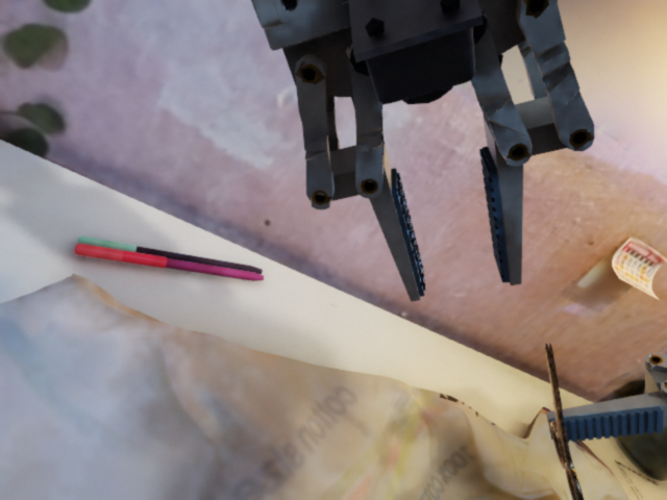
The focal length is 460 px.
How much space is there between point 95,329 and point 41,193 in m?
0.211

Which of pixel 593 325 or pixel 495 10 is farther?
pixel 593 325

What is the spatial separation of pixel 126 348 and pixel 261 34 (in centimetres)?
25.9

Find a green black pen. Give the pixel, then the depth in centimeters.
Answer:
[169, 254], 41.7 centimeters

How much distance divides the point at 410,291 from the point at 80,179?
387mm

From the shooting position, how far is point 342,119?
1.320ft

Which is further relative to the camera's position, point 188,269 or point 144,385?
point 188,269

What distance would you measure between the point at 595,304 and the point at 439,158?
9.70 inches

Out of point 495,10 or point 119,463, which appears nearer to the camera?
point 495,10

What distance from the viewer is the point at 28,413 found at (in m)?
0.246

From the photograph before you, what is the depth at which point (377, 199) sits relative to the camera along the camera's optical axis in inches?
6.67

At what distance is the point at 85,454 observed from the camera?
0.250 meters

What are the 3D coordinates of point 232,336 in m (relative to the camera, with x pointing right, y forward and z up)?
(-0.087, 0.394, -0.075)

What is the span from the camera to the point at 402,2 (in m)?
0.102

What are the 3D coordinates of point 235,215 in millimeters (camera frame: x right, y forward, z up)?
(-102, 475, 36)

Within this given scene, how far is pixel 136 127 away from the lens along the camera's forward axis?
42.7cm

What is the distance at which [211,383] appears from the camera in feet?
1.014

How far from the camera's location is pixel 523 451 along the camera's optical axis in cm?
40.7
